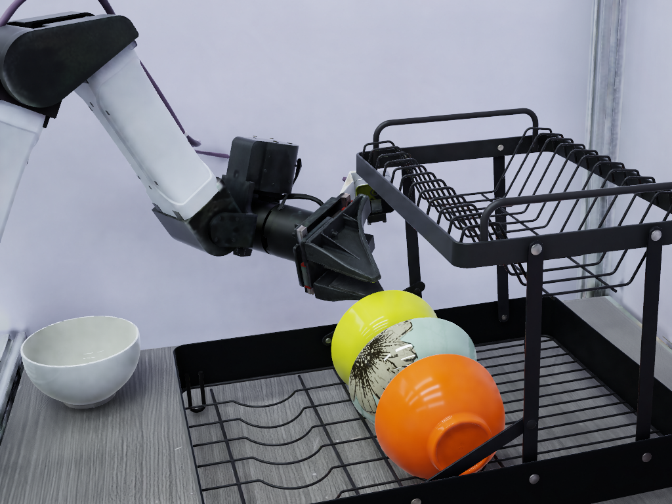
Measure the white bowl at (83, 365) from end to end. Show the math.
Actual size: about 11.0 cm
Endpoints: (27, 374), (140, 351)
Size in the image = sqrt((140 - 27)^2 + (374 - 351)^2) = 115 px
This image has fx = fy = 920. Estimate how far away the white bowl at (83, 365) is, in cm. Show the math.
Distance = focal length * actual size / size in the image = 920 * 11.0 / 115 = 88.0 cm
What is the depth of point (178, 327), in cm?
115.3
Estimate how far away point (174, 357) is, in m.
0.866
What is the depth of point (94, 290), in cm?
111.7
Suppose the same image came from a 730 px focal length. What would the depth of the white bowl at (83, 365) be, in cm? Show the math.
Distance = focal length * actual size / size in the image = 730 * 11.0 / 115 = 69.8 cm
